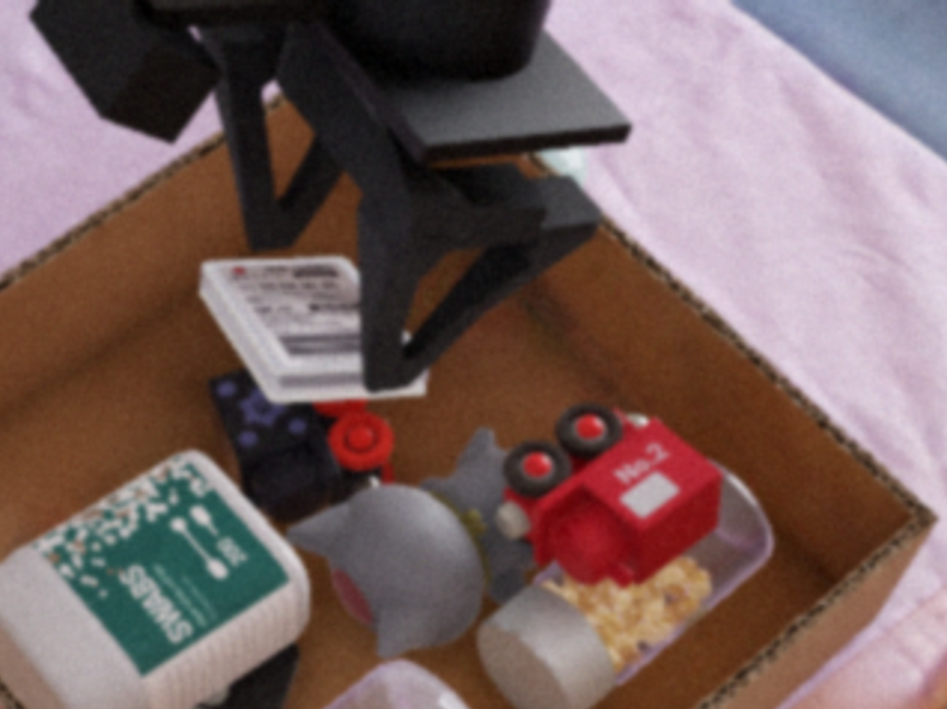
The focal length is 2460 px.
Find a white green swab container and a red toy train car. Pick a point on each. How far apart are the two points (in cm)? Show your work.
White green swab container: pixel (135, 570), depth ≈ 71.2 cm
Red toy train car: pixel (620, 531), depth ≈ 71.5 cm
Offset across the image ≈ 14.1 cm
Depth offset = 71.5 - 71.2 = 0.3 cm
Straight-line distance = √(offset across the image² + depth offset²) = √(14.1² + 0.3²) = 14.1 cm
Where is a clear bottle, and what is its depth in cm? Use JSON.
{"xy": [641, 627], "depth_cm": 73.1}
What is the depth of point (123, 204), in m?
0.765
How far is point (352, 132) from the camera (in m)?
0.624
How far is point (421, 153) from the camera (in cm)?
59.6
